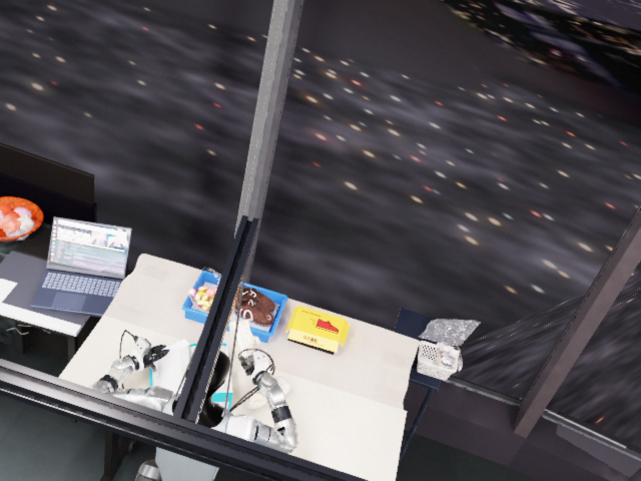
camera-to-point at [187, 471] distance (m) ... 2.1
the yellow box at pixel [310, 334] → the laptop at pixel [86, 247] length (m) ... 1.1
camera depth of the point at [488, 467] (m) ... 3.4
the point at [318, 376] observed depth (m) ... 2.7
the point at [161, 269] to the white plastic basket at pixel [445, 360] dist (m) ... 1.3
